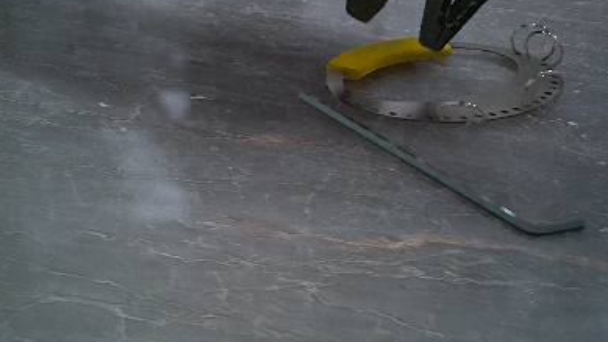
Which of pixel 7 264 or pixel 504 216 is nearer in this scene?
pixel 7 264

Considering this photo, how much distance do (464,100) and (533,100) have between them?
0.036m

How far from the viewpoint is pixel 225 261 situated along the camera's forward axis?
93.2 centimetres

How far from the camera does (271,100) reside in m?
1.107

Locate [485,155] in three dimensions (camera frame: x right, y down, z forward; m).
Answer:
(0.080, -0.007, 1.077)

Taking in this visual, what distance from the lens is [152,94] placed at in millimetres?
1095

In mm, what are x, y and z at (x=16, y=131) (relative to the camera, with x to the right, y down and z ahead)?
(-122, -17, 1030)

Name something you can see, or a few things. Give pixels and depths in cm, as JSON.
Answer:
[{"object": "keyring", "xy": [525, 91], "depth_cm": 115.5}, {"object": "hex key", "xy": [496, 210], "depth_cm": 100.8}]

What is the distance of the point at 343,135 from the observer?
3.535 ft

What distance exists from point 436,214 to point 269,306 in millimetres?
129

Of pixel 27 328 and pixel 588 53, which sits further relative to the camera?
pixel 588 53

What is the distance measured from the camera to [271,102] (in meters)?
1.105

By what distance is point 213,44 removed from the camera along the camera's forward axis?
117.1 cm

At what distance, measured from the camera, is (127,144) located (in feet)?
3.389

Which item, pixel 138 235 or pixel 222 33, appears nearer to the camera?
pixel 138 235

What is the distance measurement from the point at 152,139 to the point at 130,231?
10.2 cm

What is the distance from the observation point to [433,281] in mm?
939

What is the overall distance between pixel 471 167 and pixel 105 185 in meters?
0.170
